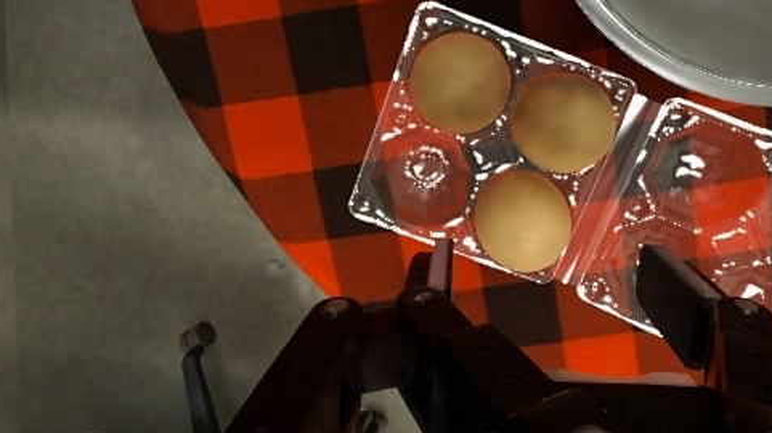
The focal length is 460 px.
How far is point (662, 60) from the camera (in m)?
0.163
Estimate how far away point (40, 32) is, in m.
0.970
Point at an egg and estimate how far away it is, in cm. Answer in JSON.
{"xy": [535, 230], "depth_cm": 18.6}
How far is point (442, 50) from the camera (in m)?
0.181
